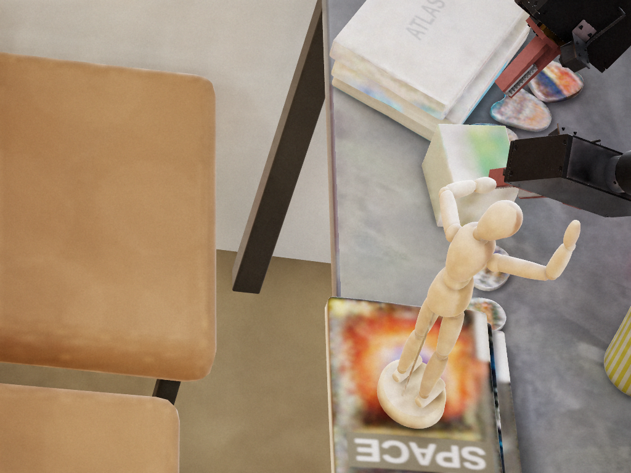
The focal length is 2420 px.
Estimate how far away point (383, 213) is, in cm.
257.4
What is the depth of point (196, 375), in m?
2.815
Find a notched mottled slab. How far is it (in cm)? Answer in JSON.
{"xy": [535, 113], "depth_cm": 270.2}
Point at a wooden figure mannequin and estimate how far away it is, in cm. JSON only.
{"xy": [400, 381], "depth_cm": 235.4}
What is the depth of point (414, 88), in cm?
258.8
